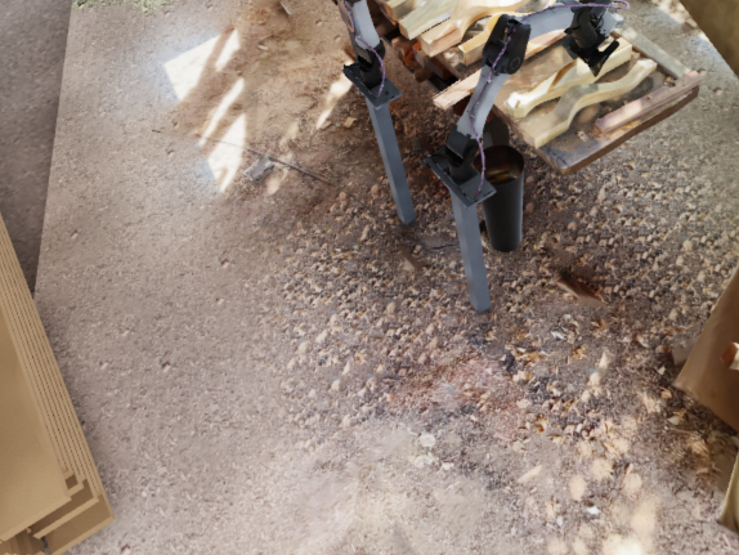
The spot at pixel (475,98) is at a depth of two hundred fourteen centimetres.
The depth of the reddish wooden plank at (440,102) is two hundred forty-seven centimetres.
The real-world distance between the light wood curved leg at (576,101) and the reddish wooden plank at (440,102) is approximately forty-one centimetres.
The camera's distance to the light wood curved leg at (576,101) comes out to two hundred thirty-one centimetres.
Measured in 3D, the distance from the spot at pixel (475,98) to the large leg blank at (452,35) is fifty-four centimetres.
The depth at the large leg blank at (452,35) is two hundred fifty-eight centimetres.
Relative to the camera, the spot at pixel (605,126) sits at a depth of two hundred thirty centimetres.
